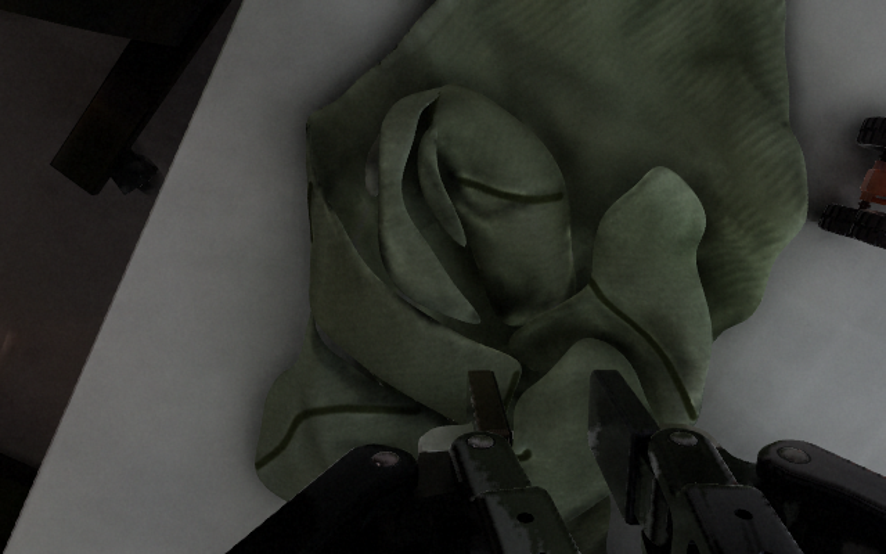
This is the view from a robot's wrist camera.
Query: Gripper-to-spot at (861, 190) alignment offset, please. Answer in inches.
Result: right 6.6 inches, up 1.6 inches
Query: In this wrist-cam shot, is the spot at (154, 373) right of the fingers? Reply YES or NO.
Result: NO
Query: Distance and direction, both horizontal and vertical, from the gripper's aim to the spot at (317, 42), in inches?
Result: left 3.2 inches, up 4.2 inches
